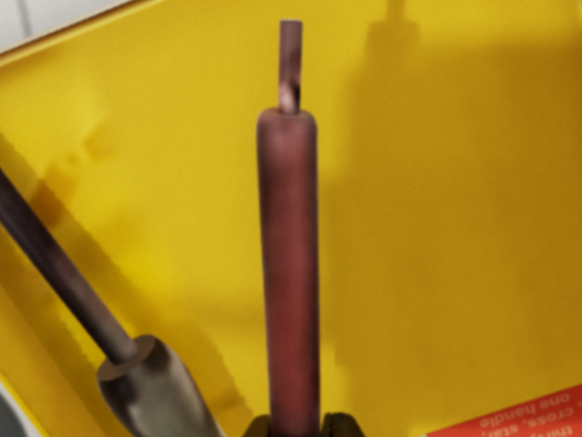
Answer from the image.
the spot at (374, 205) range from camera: 4.3 in
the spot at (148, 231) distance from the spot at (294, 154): 1.9 in
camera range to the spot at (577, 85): 3.9 in
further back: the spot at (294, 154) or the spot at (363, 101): the spot at (363, 101)
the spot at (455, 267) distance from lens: 4.4 in
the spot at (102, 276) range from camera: 4.5 in
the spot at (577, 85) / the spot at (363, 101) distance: 1.3 in
